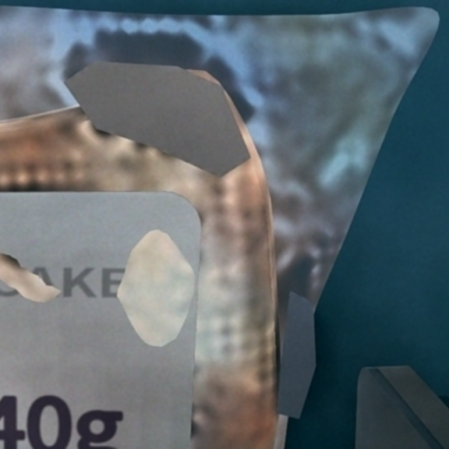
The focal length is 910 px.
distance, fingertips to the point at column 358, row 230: 2 in.
